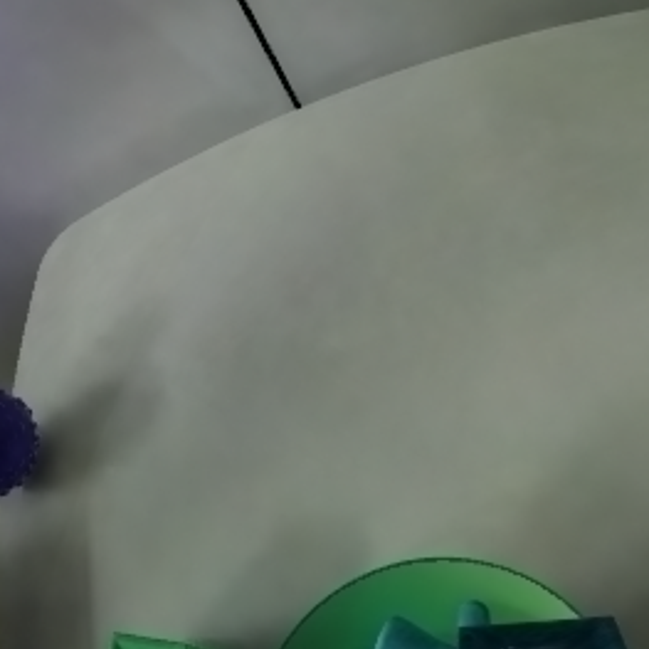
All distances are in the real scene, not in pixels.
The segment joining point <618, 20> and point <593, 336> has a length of 394 mm.
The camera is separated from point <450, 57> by 602 mm.
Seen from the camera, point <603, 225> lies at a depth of 404 mm.
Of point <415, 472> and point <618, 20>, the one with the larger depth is point <618, 20>.
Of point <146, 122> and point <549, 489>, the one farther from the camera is point <146, 122>.
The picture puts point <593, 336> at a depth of 356 mm.
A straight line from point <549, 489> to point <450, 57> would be 454 mm long.
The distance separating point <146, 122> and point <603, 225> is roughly 451 mm.
